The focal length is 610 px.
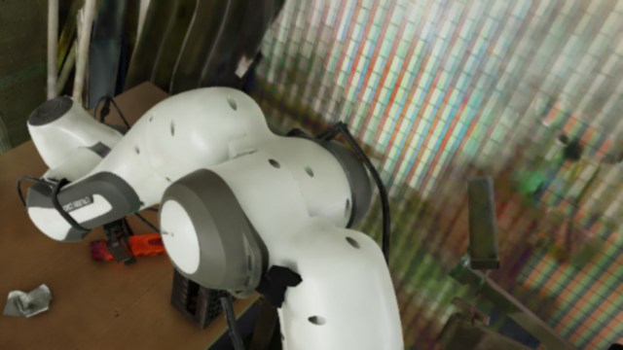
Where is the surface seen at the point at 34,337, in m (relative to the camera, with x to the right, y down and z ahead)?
(-0.447, 0.263, 0.986)

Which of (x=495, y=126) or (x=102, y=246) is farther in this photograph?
(x=495, y=126)

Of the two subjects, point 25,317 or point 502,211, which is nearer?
point 25,317

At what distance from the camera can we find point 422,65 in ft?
4.366

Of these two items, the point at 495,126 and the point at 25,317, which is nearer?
the point at 25,317

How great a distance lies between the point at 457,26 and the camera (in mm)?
1243

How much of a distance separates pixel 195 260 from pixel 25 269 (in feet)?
2.269

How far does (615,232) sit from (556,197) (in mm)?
134

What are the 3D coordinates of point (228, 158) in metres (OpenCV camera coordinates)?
(-0.082, -0.016, 0.598)

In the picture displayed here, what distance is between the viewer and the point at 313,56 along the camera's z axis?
58.80 inches

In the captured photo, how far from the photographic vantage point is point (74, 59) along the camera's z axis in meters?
1.994

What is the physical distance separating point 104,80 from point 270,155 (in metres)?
1.739

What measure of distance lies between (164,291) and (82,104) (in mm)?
1093

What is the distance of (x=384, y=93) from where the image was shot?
4.668ft

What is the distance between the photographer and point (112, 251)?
1.019 meters

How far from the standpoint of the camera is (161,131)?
62.6cm

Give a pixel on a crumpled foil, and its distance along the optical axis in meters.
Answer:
(23,307), 1.015 meters

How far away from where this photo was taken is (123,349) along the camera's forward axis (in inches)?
39.54
